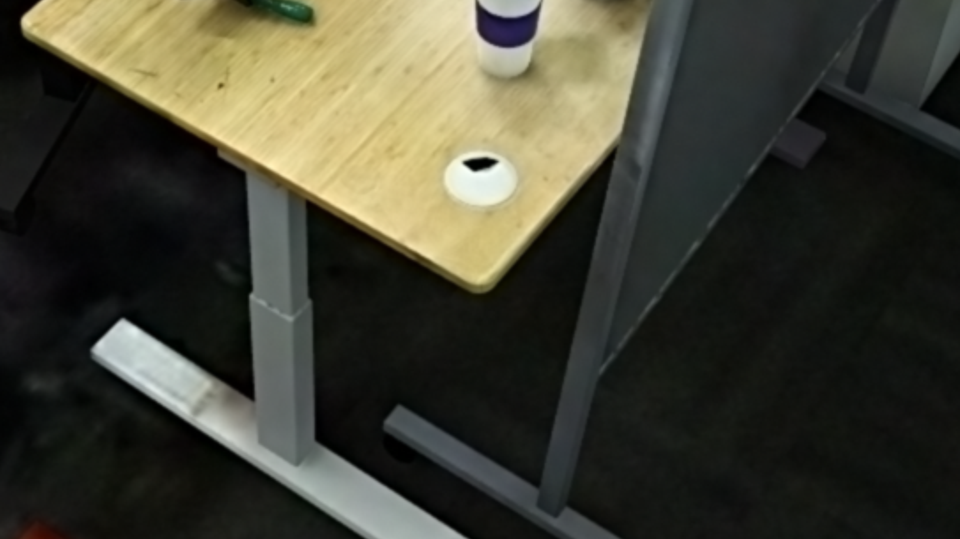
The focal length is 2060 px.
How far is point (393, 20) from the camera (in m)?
2.772
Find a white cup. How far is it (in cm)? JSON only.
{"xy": [510, 36], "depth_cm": 262.8}
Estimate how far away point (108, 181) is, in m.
3.678
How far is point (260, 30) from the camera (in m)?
2.764
